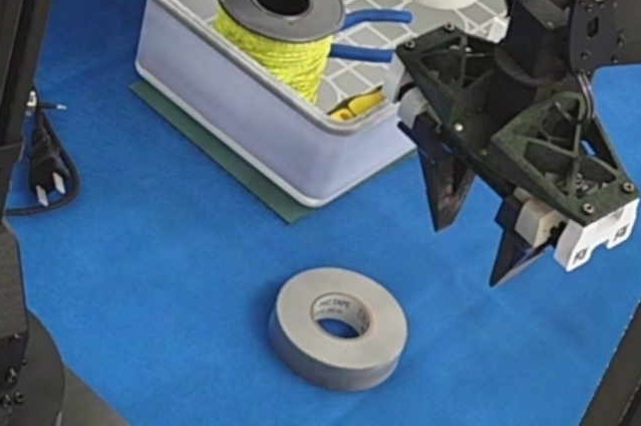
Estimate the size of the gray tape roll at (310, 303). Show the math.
True size ≈ 7.4 cm
Edge pixels: (274, 308), (401, 350)
Size in pixels = √((401 - 274)² + (350 - 308)²) = 134 px
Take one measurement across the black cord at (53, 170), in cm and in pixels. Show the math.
True size ≈ 3.1 cm
Edge pixels: (29, 163), (79, 178)
Size in pixels = √((79 - 29)² + (178 - 163)²) = 52 px
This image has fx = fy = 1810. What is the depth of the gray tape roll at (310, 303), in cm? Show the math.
Depth = focal length · true size / size in pixels = 1810 · 7.4 / 134 = 100.0 cm
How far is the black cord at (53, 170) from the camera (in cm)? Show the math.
Depth = focal length · true size / size in pixels = 1810 · 3.1 / 52 = 107.9 cm
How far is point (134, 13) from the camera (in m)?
1.200
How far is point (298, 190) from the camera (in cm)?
108.0
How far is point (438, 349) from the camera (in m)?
1.028
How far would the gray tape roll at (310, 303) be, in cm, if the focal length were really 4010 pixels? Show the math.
Depth = focal length · true size / size in pixels = 4010 · 7.4 / 134 = 221.4 cm
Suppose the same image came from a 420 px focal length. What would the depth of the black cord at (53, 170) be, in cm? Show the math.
Depth = focal length · true size / size in pixels = 420 · 3.1 / 52 = 25.0 cm
